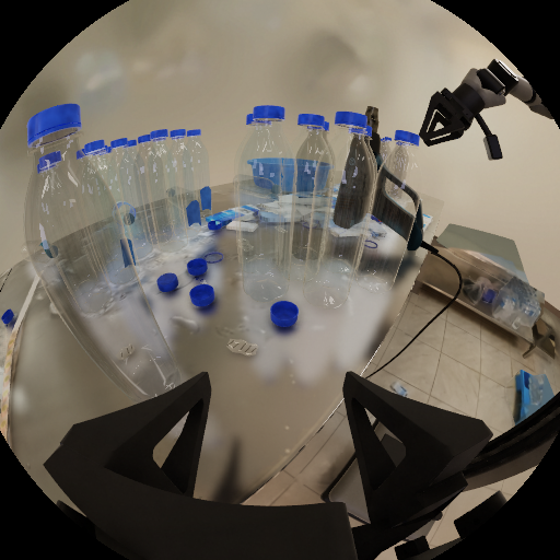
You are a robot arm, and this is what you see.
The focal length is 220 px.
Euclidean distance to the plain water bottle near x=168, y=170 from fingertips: 312mm
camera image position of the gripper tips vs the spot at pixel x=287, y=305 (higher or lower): lower
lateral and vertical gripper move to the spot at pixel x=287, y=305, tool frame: 13mm right, 11mm down
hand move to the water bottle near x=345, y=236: 63mm right, 67mm up, 103mm forward
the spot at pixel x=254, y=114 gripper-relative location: 18mm left, 177mm up, 95mm forward
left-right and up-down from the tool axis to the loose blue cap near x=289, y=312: 15mm right, 17mm down
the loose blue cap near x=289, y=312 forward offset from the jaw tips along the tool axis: 132mm
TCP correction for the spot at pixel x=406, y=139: 134mm right, 175mm up
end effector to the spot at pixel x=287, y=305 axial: 136mm
